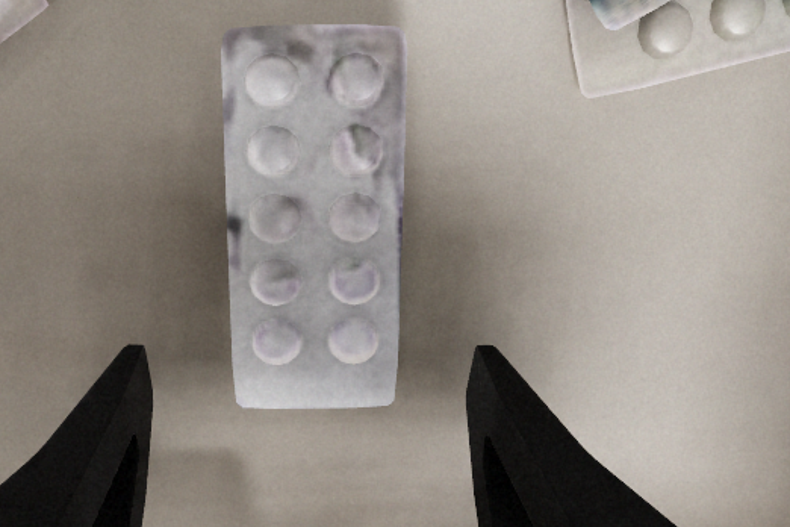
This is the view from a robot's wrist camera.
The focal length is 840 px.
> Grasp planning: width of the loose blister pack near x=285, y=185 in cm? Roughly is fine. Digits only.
3
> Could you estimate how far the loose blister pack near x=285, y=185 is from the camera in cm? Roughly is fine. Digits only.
17
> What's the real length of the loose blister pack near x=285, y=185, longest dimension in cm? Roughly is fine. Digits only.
8
